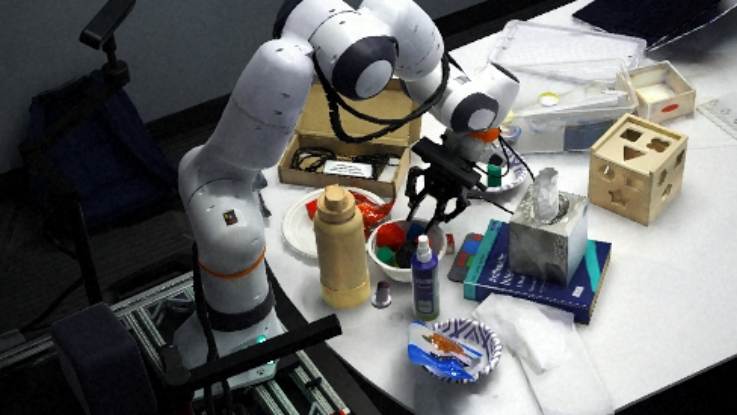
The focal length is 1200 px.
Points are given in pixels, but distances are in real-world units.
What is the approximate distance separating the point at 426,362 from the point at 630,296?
1.524 feet

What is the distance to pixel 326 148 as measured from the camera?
2.64 metres

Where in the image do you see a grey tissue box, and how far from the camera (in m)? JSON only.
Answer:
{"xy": [550, 239], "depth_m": 2.168}

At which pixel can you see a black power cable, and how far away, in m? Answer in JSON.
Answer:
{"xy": [307, 154], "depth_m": 2.647}

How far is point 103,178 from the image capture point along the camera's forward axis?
3.68 metres

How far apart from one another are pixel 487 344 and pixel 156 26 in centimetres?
202.2

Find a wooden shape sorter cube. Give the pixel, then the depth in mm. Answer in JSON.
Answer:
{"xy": [648, 169], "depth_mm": 2333}

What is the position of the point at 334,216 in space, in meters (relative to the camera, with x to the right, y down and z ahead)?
(-0.061, 0.016, 2.149)

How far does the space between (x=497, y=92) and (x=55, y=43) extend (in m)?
1.92

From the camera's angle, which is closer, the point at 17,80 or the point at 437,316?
the point at 437,316

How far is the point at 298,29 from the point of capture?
1830 mm

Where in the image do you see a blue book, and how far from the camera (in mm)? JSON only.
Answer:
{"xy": [491, 267], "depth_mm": 2283}

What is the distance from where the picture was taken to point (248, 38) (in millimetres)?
3988

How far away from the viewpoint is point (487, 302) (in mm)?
2238

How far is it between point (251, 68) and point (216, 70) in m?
2.24

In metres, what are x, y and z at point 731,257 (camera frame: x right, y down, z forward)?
(0.701, 0.096, 2.322)

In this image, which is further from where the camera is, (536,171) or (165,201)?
(165,201)

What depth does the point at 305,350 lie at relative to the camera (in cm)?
221.0

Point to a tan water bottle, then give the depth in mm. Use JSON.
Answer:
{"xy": [346, 246], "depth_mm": 2186}

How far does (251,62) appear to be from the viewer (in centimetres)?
180.7

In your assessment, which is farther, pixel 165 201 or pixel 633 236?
pixel 165 201

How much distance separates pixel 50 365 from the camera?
2220mm
